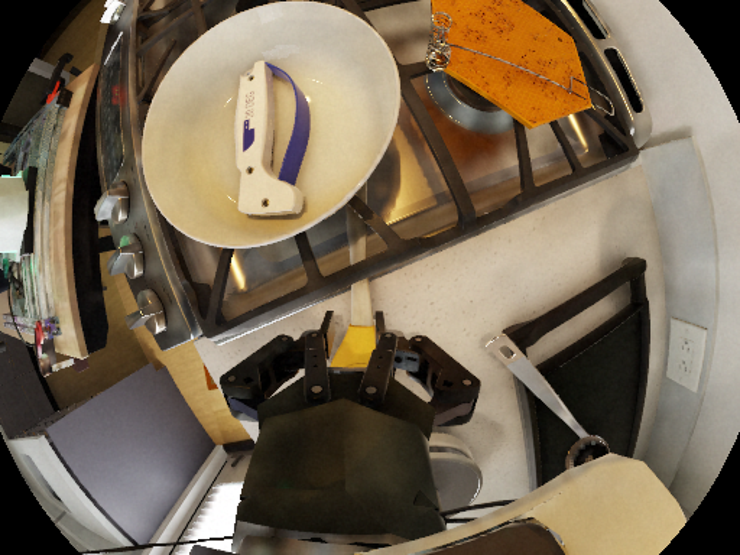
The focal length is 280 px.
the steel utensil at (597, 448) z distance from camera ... 24 cm
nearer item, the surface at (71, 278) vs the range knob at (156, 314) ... the range knob at (156, 314)
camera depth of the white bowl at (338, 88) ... 19 cm
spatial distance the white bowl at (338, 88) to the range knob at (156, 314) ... 28 cm
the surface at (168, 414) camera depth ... 109 cm
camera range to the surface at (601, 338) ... 24 cm
